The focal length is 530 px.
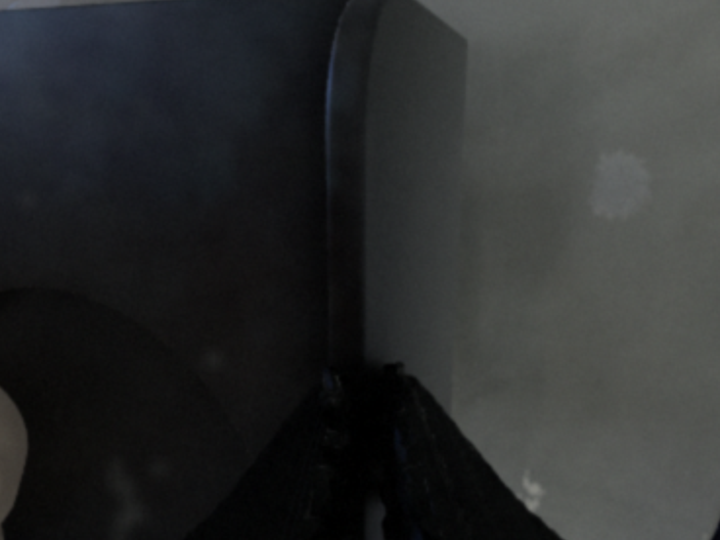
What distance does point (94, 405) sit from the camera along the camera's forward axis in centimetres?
10.4

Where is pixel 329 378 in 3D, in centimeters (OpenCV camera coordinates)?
(-0.4, 1.3, 6.4)

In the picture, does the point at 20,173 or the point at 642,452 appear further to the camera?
the point at 642,452

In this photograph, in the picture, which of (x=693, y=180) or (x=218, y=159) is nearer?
(x=218, y=159)

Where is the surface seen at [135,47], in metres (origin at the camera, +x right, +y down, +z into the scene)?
(-0.033, -0.033, 0.076)

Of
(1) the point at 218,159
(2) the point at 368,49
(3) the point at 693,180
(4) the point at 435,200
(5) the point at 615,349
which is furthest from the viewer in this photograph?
(5) the point at 615,349

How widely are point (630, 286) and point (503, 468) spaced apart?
0.092m

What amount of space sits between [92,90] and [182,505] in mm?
76

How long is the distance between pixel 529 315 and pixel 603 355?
3.0 cm

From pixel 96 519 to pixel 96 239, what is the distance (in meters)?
0.062

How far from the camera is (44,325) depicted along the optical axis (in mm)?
102

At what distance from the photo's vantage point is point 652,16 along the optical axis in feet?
0.540

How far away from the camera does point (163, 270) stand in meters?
0.087

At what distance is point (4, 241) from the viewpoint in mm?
96

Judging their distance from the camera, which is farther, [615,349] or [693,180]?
[615,349]

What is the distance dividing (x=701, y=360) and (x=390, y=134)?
0.180 metres

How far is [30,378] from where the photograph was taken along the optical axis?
10.8 cm

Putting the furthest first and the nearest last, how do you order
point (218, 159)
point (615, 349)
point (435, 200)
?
point (615, 349)
point (435, 200)
point (218, 159)

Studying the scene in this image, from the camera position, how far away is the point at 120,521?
0.366ft

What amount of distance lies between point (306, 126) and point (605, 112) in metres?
0.143

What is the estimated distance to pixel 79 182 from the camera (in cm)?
8.7

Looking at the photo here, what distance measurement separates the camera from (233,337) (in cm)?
8.6

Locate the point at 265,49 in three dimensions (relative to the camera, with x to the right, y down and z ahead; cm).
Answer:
(-1.3, -3.0, 7.0)
